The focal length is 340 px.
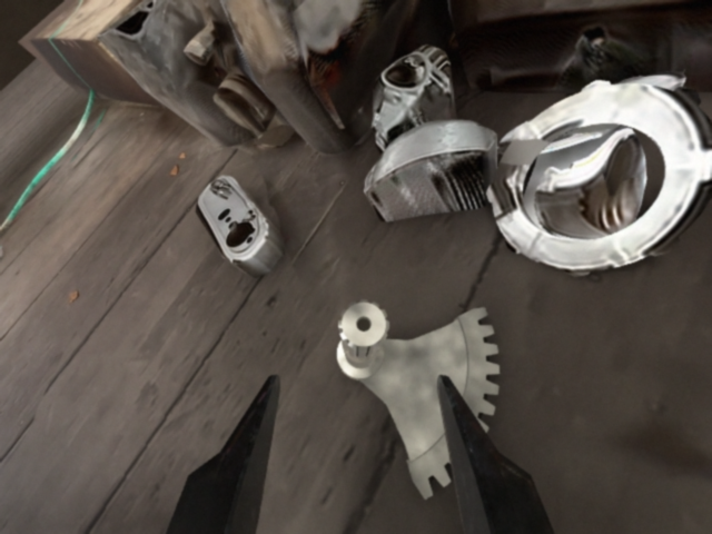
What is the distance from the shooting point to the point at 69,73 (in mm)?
684

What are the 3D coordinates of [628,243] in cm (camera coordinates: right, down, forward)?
(14.1, -1.2, 17.7)

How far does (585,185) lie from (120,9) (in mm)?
685

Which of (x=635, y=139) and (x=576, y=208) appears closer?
(x=635, y=139)

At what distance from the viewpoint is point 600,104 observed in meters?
0.173

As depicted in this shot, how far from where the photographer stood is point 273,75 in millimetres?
265

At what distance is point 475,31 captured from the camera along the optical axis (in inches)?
10.29

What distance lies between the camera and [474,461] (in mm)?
78

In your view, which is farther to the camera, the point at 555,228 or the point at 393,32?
the point at 393,32

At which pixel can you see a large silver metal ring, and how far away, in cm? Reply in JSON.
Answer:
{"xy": [672, 128], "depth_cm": 15.7}

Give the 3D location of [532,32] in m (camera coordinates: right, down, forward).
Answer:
(0.124, -0.165, 0.239)

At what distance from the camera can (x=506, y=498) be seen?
2.80 inches

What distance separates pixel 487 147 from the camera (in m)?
0.207

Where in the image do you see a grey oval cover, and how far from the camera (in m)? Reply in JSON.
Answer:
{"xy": [246, 219], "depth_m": 0.306}

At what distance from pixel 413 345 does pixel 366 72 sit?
0.236 metres

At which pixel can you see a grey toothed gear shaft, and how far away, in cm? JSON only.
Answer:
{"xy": [378, 363], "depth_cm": 19.4}

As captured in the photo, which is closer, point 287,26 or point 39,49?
point 287,26

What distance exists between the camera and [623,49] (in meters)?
0.220

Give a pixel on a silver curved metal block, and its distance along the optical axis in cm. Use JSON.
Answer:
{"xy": [450, 170], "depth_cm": 21.9}

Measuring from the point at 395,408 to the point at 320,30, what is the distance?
0.257m

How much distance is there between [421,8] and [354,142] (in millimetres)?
131
